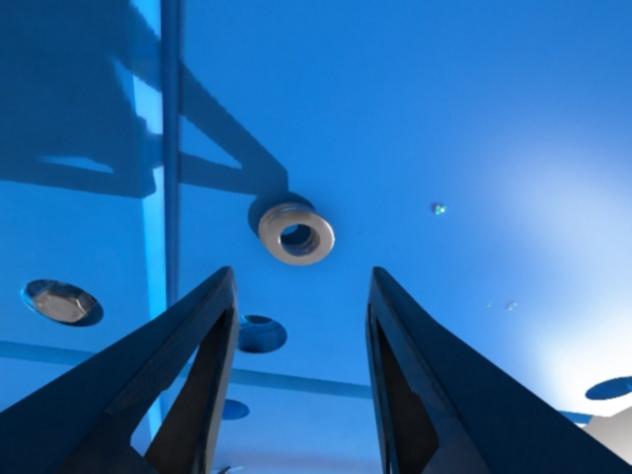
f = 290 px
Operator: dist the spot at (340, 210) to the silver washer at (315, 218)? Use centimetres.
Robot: 1.5 centimeters
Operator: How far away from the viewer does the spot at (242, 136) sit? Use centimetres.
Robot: 10.9 centimeters
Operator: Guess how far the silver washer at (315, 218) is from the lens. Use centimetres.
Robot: 12.0 centimeters
